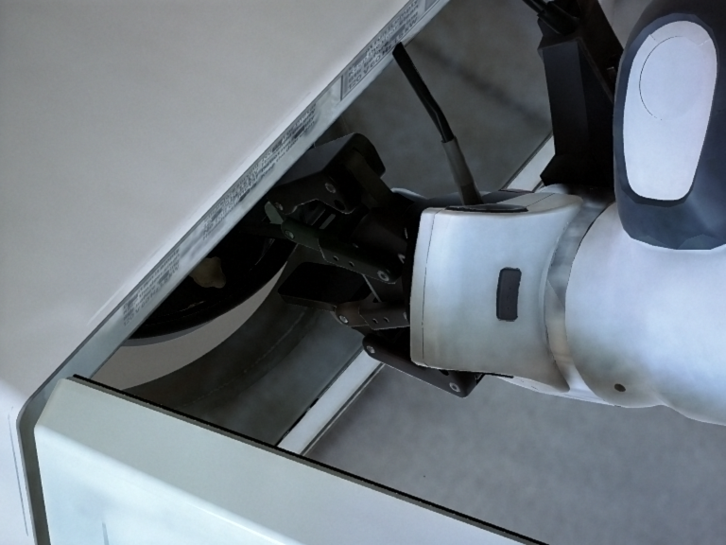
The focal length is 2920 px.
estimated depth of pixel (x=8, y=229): 111 cm
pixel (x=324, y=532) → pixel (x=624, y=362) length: 17 cm
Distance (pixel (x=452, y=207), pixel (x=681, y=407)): 12 cm
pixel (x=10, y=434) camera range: 109 cm
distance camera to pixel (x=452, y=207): 116 cm
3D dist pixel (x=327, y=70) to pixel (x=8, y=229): 14 cm
